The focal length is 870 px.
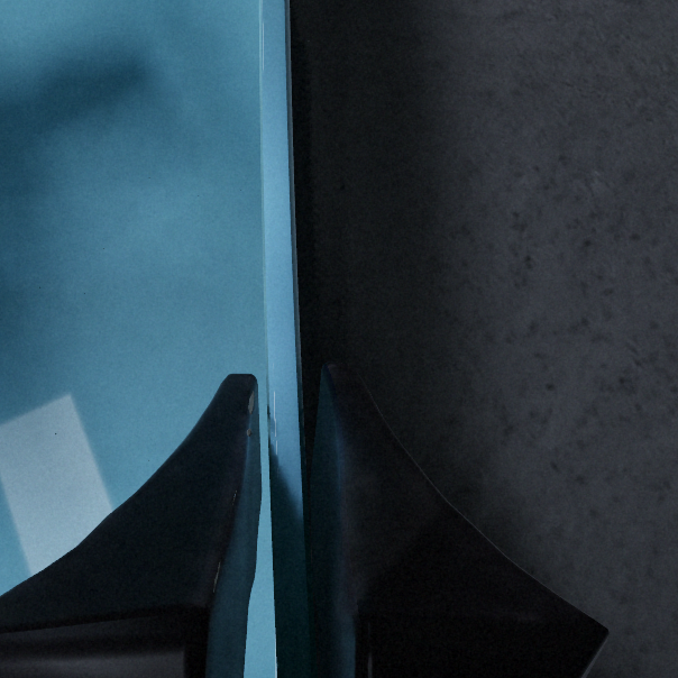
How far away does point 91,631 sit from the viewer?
6.8 centimetres

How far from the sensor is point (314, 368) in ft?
0.78

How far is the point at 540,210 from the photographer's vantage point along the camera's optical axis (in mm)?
255

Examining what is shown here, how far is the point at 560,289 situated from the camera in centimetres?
24.5

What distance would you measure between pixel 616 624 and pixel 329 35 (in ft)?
0.63

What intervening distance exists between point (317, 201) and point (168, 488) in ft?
0.57

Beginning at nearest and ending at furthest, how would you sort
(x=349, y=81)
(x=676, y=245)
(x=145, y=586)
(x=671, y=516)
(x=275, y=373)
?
(x=145, y=586) < (x=275, y=373) < (x=671, y=516) < (x=676, y=245) < (x=349, y=81)

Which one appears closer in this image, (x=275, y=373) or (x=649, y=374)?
(x=275, y=373)

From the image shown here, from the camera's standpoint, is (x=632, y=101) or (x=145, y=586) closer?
(x=145, y=586)

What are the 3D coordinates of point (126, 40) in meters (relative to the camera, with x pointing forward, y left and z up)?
(0.269, 0.065, 0.091)

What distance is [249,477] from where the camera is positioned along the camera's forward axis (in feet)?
0.37

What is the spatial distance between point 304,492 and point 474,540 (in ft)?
0.12

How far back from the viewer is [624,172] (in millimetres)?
260

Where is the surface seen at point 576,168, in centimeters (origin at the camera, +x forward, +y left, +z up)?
(26.0, -7.0, 5.0)

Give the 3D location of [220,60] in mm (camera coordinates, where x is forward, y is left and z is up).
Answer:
(265, 36, 84)

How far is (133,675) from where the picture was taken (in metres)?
0.07

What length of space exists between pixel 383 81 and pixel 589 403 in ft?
0.39

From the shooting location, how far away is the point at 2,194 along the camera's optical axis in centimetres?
25.0

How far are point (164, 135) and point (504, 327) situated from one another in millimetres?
113

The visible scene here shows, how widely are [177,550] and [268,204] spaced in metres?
0.06

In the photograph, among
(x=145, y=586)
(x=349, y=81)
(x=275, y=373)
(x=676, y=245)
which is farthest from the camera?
(x=349, y=81)

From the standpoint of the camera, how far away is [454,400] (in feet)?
0.77
